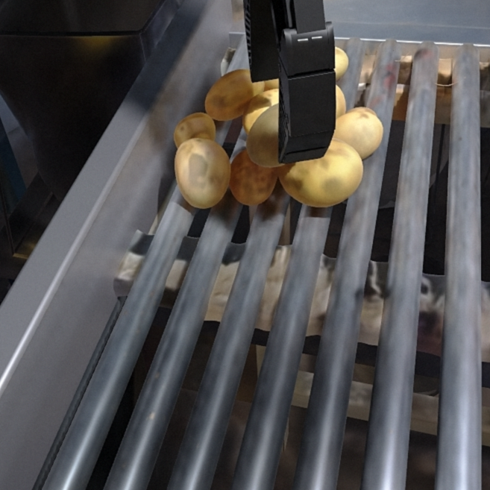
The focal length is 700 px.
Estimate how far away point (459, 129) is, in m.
0.53
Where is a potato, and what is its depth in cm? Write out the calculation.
Position in the image: (192, 169)
Endpoints: (202, 138), (202, 208)
Size in pixels = 208 - 138 = 70 px
Actual size ≈ 4.9 cm
Distance = focal length · actual size / size in pixels = 700 · 4.9 / 70 = 49.0 cm
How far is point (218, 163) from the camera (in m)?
0.48
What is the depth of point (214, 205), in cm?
50.0
